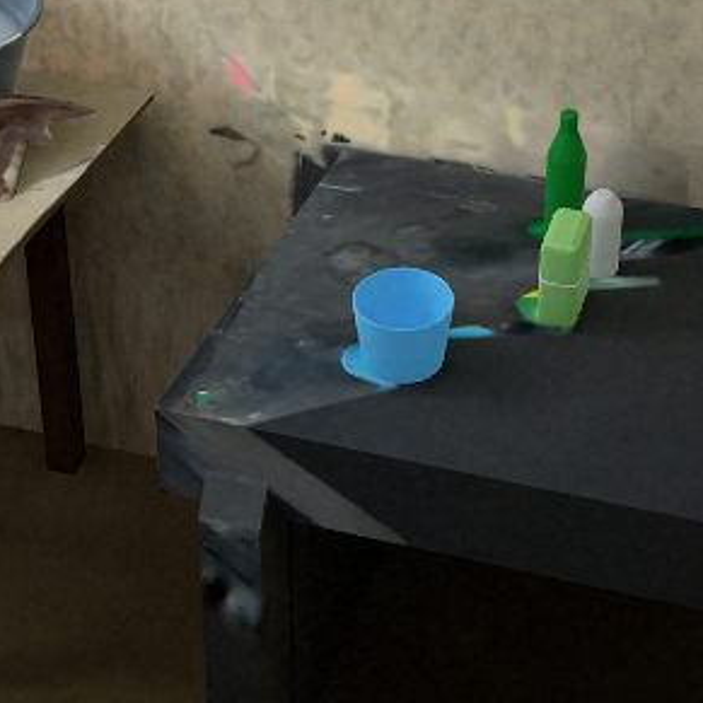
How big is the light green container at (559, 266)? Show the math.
Actual size ≈ 14.8 cm
Edges: (560, 325), (569, 207)
Size in the image = √((569 - 560)² + (325 - 207)²) = 118 px
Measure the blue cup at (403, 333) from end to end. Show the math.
Actual size ≈ 14.7 cm
Edges: (403, 268), (403, 383)
Size in the image = 383 - 268 = 115 px
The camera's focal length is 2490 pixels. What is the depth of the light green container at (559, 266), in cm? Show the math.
Distance = focal length × actual size / size in the image = 2490 × 14.8 / 118 = 312.3 cm
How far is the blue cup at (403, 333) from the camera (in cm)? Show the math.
Distance = focal length × actual size / size in the image = 2490 × 14.7 / 115 = 318.3 cm
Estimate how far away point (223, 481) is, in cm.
307.2
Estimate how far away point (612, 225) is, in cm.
314.9
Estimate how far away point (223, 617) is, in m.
3.17
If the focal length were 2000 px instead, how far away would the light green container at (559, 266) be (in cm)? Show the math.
Distance = focal length × actual size / size in the image = 2000 × 14.8 / 118 = 250.8 cm
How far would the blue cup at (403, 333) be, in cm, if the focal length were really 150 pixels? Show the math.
Distance = focal length × actual size / size in the image = 150 × 14.7 / 115 = 19.2 cm
